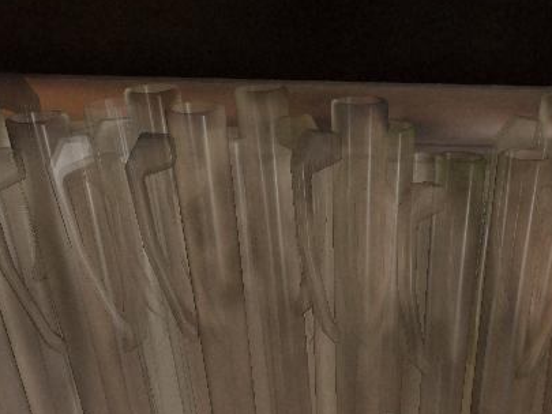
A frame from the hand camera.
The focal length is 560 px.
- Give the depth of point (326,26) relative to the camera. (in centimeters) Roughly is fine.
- approx. 12 centimeters
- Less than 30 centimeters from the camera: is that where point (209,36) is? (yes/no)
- yes
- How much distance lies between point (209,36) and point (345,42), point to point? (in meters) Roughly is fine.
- approx. 0.03 meters
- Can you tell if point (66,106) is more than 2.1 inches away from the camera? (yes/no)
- yes
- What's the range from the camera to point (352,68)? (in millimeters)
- approx. 125 millimeters
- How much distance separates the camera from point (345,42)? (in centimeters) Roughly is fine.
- approx. 12 centimeters
